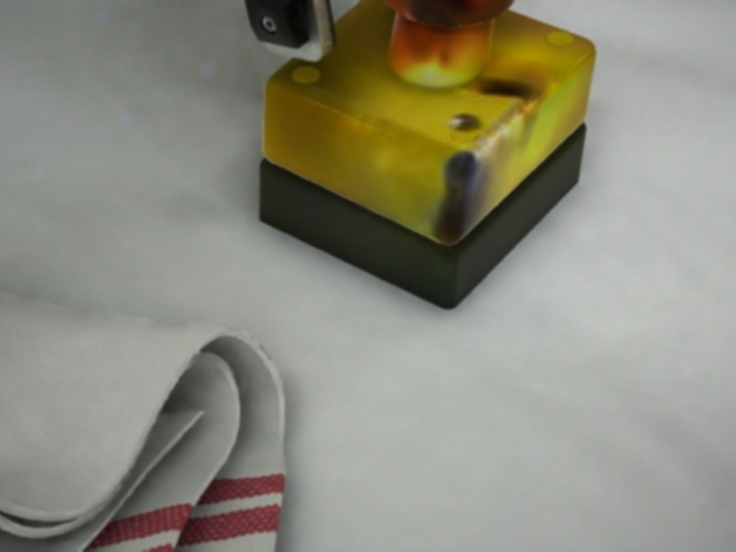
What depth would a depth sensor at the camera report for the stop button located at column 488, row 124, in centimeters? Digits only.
51.4
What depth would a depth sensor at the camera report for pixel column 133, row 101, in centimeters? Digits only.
60.3
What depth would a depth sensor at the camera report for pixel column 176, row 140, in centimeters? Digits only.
58.9
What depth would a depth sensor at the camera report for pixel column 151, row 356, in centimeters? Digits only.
46.3
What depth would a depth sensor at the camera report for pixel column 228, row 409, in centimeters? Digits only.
48.5
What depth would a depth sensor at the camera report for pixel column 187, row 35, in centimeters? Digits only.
63.0
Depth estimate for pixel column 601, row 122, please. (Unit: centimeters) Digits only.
60.1
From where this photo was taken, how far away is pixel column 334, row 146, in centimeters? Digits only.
52.6
